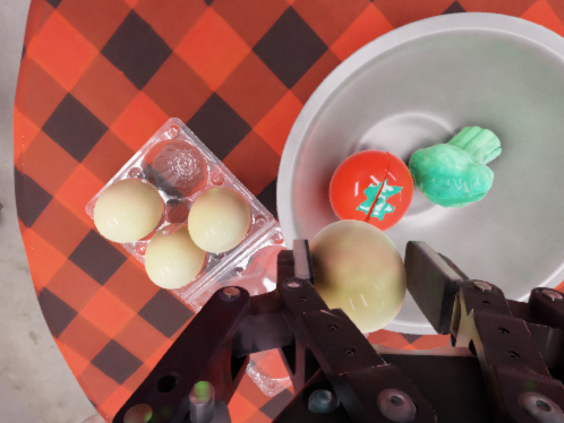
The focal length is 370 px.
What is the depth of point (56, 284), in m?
0.343
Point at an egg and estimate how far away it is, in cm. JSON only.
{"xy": [133, 205], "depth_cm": 25.3}
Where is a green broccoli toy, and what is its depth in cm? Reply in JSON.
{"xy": [443, 161], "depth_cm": 24.5}
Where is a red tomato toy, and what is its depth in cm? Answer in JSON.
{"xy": [391, 195], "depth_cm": 25.2}
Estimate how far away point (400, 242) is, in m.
0.300
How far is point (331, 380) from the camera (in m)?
0.082
